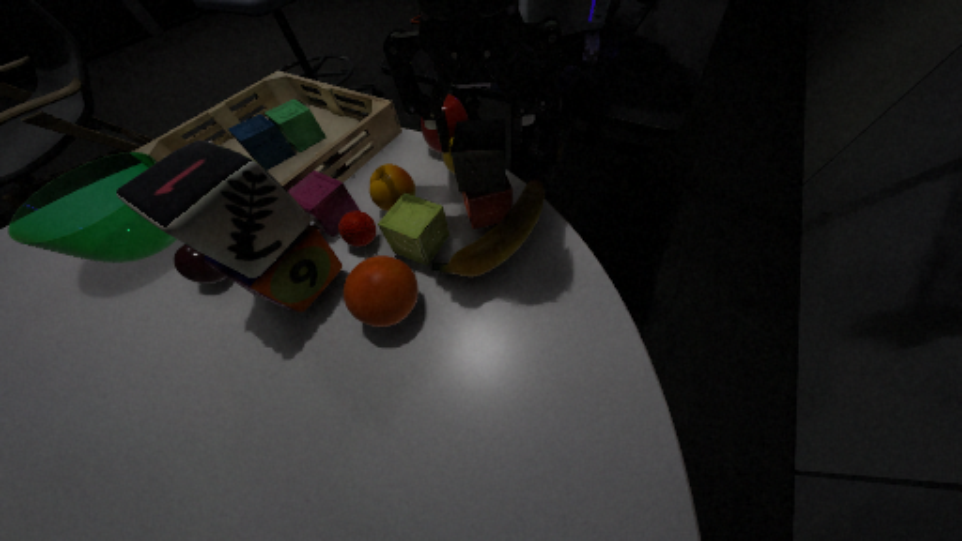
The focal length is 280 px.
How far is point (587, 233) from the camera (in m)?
1.258
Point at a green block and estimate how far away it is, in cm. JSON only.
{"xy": [414, 218], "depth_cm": 31.4}
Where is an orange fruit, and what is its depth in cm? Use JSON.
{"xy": [382, 293], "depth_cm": 25.3}
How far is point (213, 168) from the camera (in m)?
0.210
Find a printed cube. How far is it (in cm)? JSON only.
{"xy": [173, 194], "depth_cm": 19.9}
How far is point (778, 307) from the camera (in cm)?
101.4
